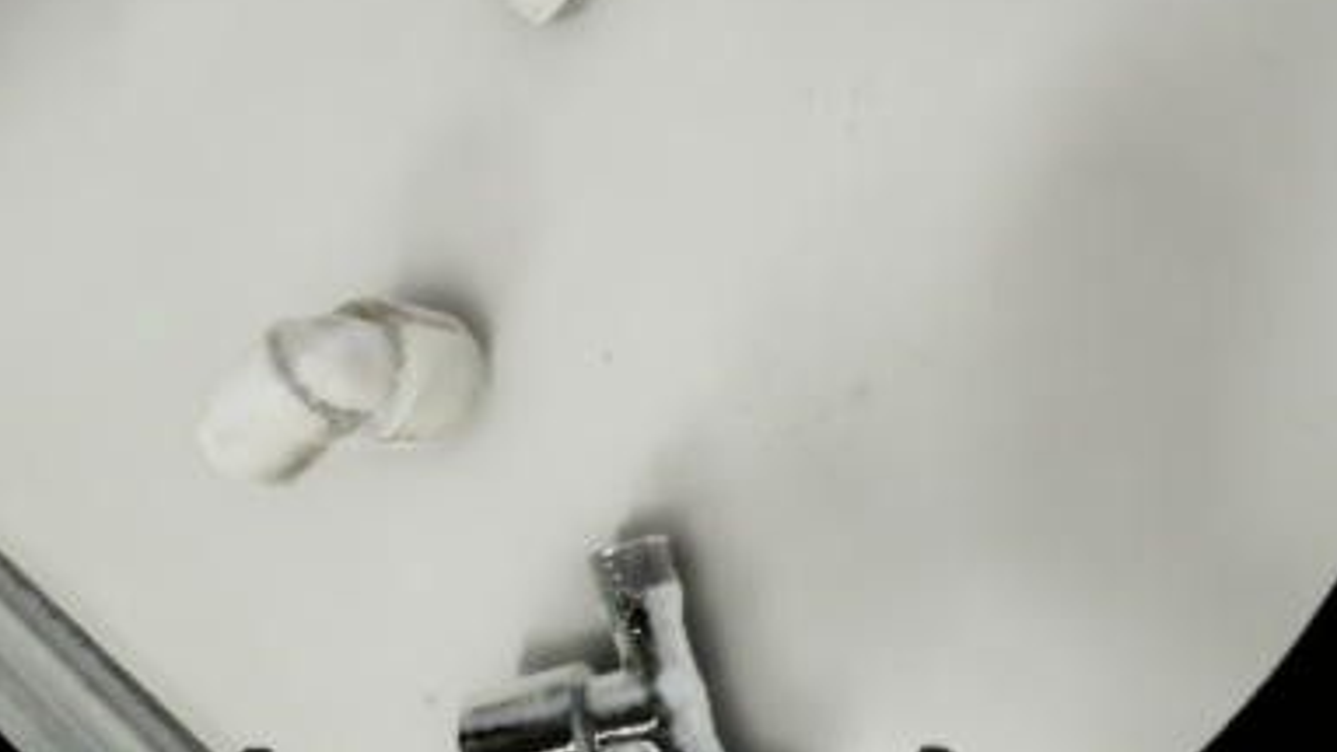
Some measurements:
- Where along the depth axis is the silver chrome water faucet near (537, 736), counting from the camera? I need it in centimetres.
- 20.4 centimetres.
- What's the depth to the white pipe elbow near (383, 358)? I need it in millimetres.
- 222 millimetres.
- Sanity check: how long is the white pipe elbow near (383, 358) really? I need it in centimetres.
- 7.4 centimetres.
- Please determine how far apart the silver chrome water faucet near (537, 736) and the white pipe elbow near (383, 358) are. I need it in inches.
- 3.7 inches.
